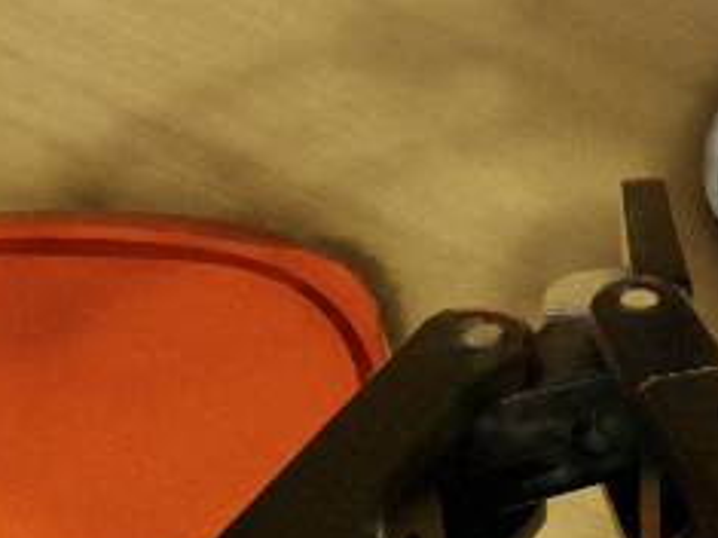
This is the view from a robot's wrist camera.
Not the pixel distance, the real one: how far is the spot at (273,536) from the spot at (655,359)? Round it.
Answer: 4 centimeters
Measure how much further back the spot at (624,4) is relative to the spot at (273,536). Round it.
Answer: 9 centimeters
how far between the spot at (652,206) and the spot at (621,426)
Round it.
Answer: 4 centimeters
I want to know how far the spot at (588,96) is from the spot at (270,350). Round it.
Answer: 8 centimeters
